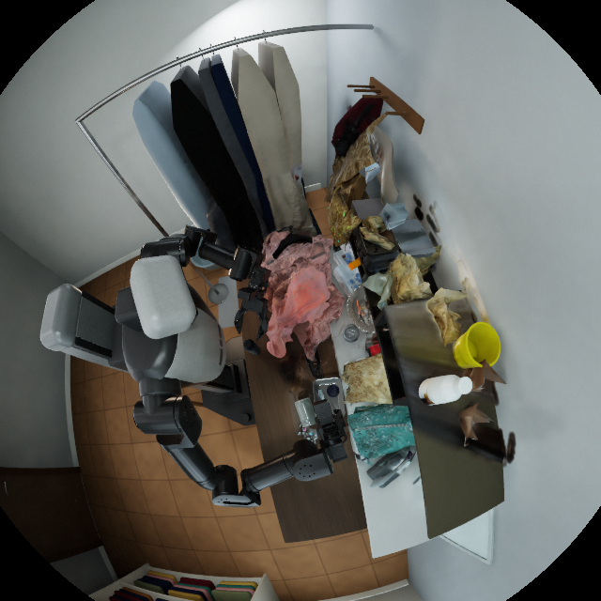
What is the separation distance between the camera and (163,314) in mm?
389

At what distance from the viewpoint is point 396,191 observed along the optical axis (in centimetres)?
66.0

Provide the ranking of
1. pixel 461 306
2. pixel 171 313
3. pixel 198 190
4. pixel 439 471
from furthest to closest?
pixel 198 190, pixel 461 306, pixel 439 471, pixel 171 313

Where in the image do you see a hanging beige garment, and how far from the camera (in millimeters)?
[269, 161], 845 millimeters

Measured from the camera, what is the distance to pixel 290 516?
30.99 inches

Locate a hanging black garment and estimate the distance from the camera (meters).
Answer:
(210, 156), 0.731 meters

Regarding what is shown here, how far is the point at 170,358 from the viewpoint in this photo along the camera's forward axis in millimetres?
481

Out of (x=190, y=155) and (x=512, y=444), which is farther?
(x=190, y=155)

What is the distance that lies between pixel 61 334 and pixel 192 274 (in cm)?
194.0

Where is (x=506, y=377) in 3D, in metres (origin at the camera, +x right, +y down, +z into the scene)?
(0.519, 0.193, 0.461)

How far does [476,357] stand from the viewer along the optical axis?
55.8 centimetres

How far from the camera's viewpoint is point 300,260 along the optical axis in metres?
1.168

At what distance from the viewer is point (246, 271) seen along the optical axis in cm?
90.7

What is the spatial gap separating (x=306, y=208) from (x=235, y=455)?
1707 millimetres

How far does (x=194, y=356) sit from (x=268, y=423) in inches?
22.97

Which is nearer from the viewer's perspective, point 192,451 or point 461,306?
point 192,451

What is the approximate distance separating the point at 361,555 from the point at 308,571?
16.43 inches

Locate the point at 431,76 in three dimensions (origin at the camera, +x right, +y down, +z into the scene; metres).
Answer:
(0.381, -0.652, 0.449)

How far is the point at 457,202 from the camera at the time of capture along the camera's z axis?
0.572m
